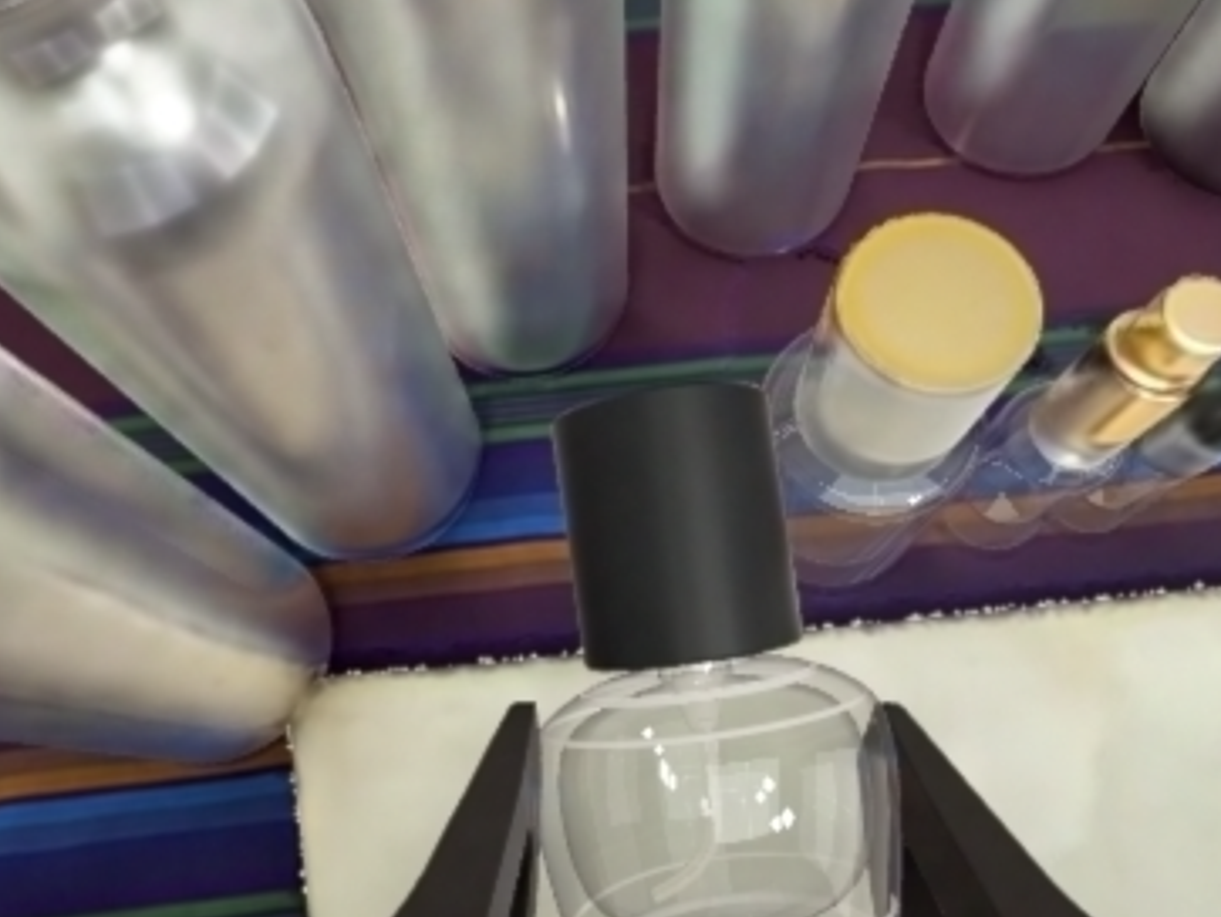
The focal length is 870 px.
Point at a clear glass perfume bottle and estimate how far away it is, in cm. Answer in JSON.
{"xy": [699, 901], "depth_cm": 8.8}
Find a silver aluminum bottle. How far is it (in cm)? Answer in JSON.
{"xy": [204, 257], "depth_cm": 10.7}
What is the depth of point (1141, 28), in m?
0.19
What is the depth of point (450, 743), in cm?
19.2
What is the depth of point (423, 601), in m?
0.21
